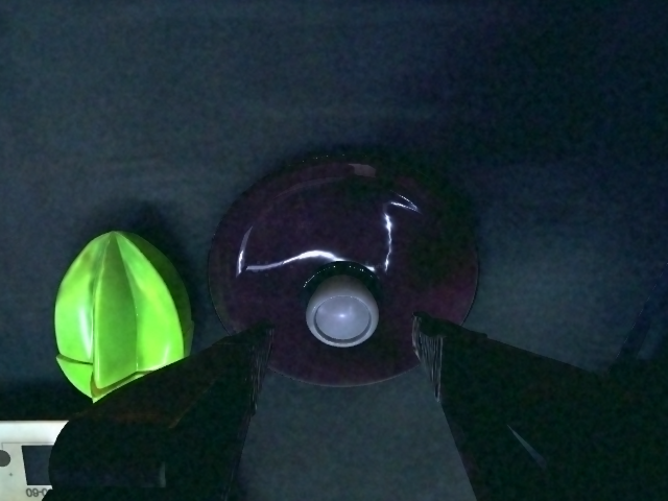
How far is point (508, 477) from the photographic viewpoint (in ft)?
0.32

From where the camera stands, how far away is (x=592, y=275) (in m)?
0.17

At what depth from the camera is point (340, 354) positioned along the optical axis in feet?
0.57

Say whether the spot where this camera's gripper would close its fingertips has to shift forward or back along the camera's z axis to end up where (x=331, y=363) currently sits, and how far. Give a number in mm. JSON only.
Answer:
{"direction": "forward", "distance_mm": 31}

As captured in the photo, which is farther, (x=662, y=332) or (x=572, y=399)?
(x=662, y=332)

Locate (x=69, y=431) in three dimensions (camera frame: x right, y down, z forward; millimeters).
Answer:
(-45, 31, 69)

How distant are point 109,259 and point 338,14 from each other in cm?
11.2

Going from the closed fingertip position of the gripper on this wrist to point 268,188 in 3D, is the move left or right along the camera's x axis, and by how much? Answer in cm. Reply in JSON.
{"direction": "left", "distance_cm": 2.7}

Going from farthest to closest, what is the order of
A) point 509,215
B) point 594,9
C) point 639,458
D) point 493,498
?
point 509,215
point 594,9
point 493,498
point 639,458

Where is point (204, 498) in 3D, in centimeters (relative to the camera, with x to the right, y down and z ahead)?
(-3.1, 5.9, 9.6)

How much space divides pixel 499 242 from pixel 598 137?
0.167ft

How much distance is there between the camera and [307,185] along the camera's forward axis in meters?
0.14

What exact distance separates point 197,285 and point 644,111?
0.603ft

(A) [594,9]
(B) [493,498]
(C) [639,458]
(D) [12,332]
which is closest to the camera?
(C) [639,458]

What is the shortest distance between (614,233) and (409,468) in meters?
0.16

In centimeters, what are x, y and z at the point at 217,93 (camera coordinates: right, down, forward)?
(-4.0, -5.4, 14.0)

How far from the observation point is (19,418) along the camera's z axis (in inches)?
7.67

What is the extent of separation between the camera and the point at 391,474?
23.5 cm

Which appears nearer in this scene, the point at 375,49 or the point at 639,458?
the point at 639,458

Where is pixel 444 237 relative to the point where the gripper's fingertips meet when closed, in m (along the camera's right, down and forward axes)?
(0.038, -0.030, 0.005)

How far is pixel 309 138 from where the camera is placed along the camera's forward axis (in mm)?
147

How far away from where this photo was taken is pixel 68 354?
15.3cm

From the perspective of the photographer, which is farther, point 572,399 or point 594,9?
point 594,9

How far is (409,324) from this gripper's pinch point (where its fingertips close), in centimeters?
3.6

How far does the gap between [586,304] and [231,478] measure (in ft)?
0.53

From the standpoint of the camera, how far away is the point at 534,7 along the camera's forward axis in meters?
0.13

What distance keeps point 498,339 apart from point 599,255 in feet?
0.18
